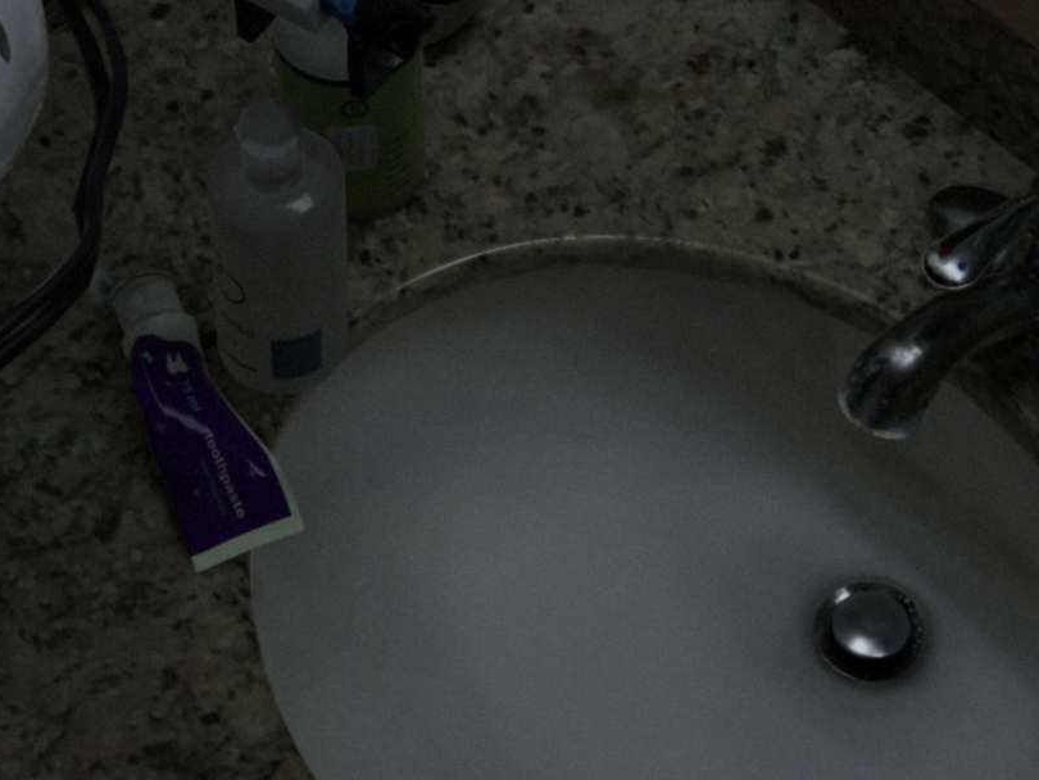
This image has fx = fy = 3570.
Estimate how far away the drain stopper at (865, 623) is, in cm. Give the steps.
Physical span ~ 3.6 cm
Edge pixels: (842, 600), (896, 654)
Apparent span = sqrt((896 - 842)**2 + (654 - 600)**2) = 76 px
Distance from the camera = focal length * physical span / apparent span = 3570 * 3.6 / 76 = 169.1 cm
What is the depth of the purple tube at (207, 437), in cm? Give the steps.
Physical span ~ 11.4 cm
Edge pixels: (160, 310), (250, 549)
Apparent span = sqrt((250 - 160)**2 + (549 - 310)**2) = 255 px
Distance from the camera = focal length * physical span / apparent span = 3570 * 11.4 / 255 = 159.6 cm
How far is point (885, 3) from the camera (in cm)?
166.0
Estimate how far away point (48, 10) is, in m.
1.697
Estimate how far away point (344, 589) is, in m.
1.619
